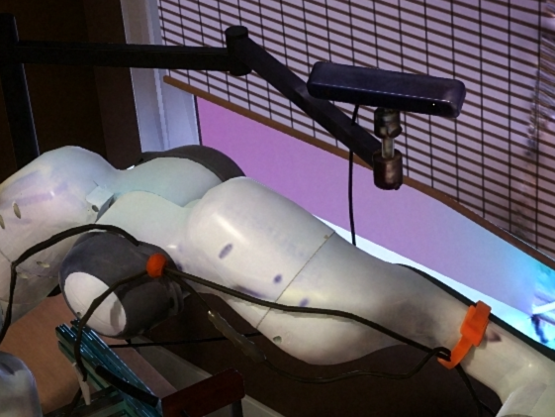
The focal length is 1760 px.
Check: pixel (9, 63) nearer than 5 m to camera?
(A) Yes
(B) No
(A)
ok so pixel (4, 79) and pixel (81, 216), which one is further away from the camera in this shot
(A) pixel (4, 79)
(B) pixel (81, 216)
(A)
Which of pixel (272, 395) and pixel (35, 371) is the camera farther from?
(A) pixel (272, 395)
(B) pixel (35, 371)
(A)
